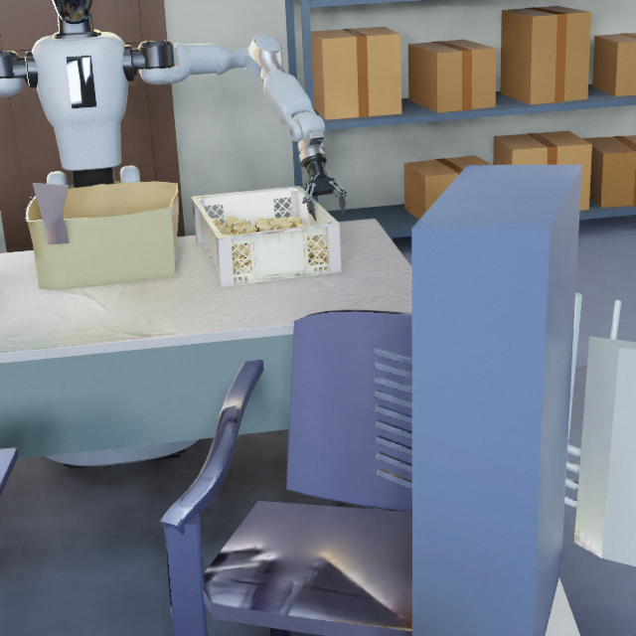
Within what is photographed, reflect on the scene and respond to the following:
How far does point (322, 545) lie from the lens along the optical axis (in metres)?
2.337

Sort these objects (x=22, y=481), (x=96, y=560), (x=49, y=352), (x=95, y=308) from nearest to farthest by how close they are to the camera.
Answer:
1. (x=49, y=352)
2. (x=95, y=308)
3. (x=96, y=560)
4. (x=22, y=481)

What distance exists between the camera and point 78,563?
3112 mm

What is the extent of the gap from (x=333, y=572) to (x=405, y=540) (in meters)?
0.190

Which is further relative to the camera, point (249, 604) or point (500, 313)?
point (249, 604)

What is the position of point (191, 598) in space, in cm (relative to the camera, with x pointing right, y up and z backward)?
(-25.1, -55.6, -220.9)

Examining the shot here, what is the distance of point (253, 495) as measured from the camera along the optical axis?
341.6 cm

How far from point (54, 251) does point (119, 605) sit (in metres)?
0.944

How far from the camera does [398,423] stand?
243.1 centimetres

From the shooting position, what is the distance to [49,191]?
2.808 m

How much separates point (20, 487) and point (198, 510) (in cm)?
151.9

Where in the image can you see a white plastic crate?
[272,255]

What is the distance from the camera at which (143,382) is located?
2649 mm

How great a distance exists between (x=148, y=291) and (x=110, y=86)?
66.7 cm

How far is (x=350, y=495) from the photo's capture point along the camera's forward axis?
2500 mm

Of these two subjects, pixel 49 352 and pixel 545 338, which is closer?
pixel 545 338

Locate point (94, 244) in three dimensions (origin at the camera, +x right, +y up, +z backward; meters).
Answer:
(-0.584, 0.191, -2.917)

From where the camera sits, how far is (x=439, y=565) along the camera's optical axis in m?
1.656

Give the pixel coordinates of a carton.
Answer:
(60, 216)
